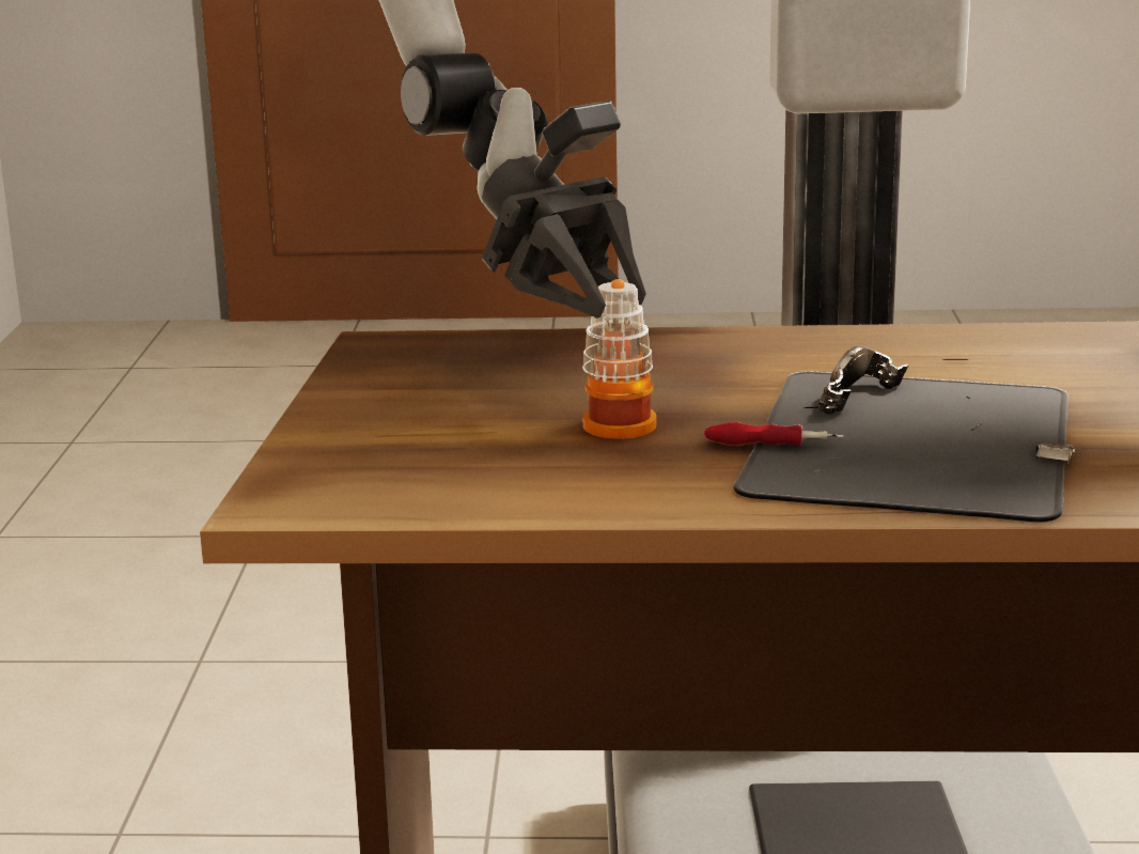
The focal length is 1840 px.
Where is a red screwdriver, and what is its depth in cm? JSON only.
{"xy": [723, 431], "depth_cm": 134.1}
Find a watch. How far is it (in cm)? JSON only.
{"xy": [861, 356], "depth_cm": 142.2}
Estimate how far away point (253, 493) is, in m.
1.293
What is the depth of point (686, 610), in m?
1.404
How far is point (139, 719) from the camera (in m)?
2.504
